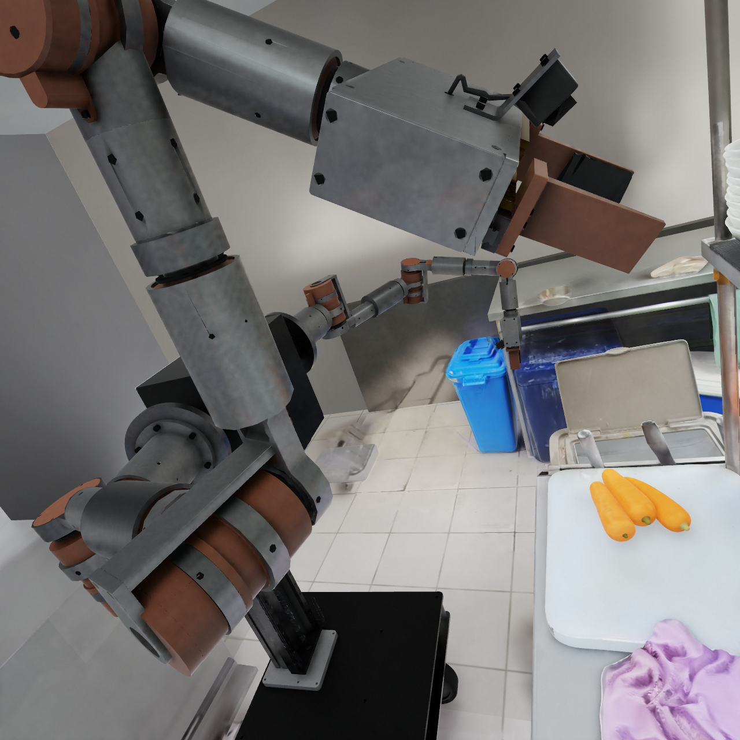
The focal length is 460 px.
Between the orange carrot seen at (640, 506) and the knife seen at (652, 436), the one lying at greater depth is the knife.
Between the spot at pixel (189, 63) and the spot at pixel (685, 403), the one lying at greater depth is the spot at pixel (685, 403).
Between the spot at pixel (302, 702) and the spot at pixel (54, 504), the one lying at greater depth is the spot at pixel (302, 702).
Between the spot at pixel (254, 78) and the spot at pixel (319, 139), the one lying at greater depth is the spot at pixel (254, 78).
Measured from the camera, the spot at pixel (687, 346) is 1.312 m away.
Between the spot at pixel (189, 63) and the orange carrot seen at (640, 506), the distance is 0.917 m.
